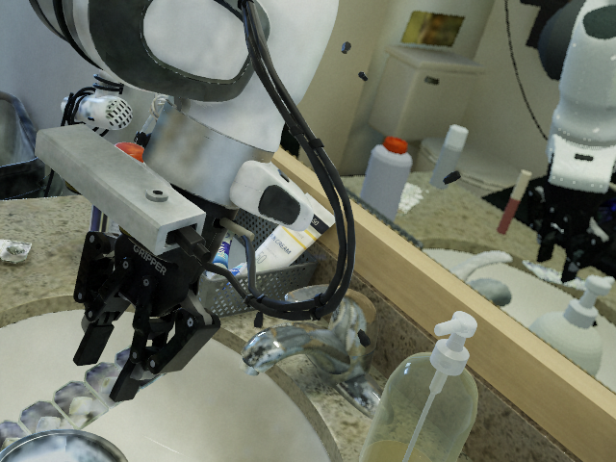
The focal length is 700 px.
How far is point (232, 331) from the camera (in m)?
0.759
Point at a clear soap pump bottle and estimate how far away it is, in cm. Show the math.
Location: (439, 427)
Edges: (388, 378), (477, 411)
Span in the image = √((477 − 388)² + (411 − 378)²) = 95 px
True span ≈ 7.6 cm
Depth = focal length × true span ÷ span in the image = 700 × 7.6 ÷ 95 = 56.0 cm
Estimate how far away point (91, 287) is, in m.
0.574
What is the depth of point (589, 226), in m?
0.571
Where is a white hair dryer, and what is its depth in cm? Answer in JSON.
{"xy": [97, 111], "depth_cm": 116.6}
